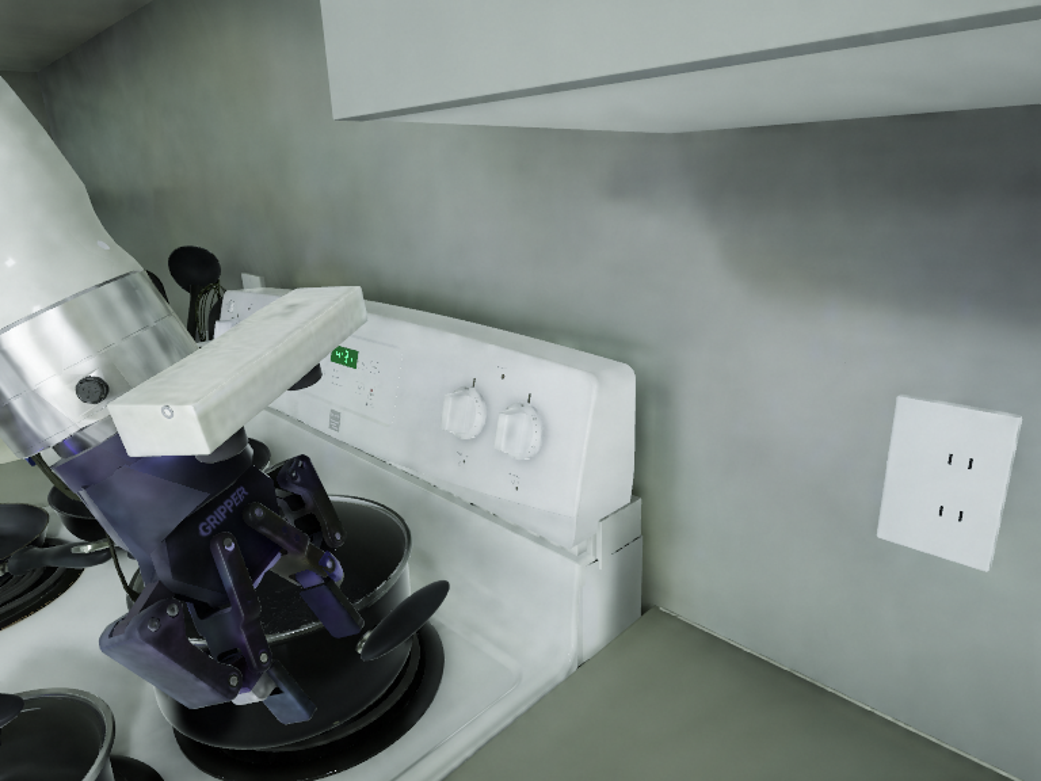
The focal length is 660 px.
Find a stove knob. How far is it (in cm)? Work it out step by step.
Pixel: (457, 408)
Edge pixels: (460, 437), (467, 386)
Span in the image = √((467 − 460)² + (437 − 386)²) = 51 px
Physical span ≈ 5.0 cm
Depth = focal length × physical span / span in the image = 660 × 5.0 / 51 = 64.7 cm
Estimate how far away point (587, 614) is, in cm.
61.0
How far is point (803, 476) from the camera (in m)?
0.54
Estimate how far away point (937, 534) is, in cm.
47.1
